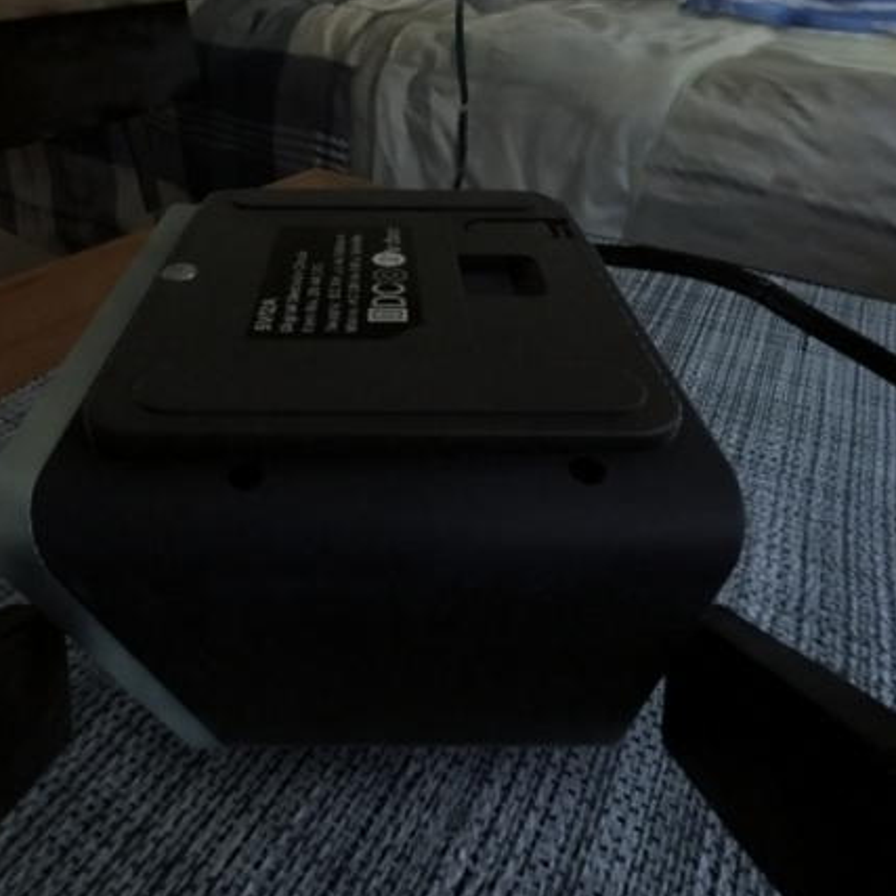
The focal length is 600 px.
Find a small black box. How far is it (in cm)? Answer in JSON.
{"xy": [244, 391], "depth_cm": 7.0}
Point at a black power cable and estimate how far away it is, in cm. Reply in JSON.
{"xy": [762, 286], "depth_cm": 10.5}
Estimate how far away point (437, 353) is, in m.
0.078
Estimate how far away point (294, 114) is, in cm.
59.3
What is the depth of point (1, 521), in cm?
6.5
